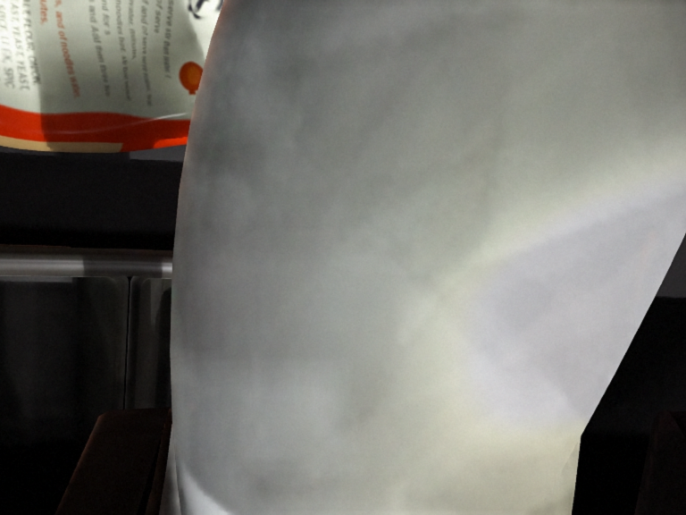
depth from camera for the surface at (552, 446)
6.1 centimeters
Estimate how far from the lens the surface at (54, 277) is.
26.3 centimeters
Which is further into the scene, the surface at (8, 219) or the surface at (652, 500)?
The surface at (8, 219)
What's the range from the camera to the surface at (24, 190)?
25.3 centimeters
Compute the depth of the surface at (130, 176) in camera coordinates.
25.9 centimeters
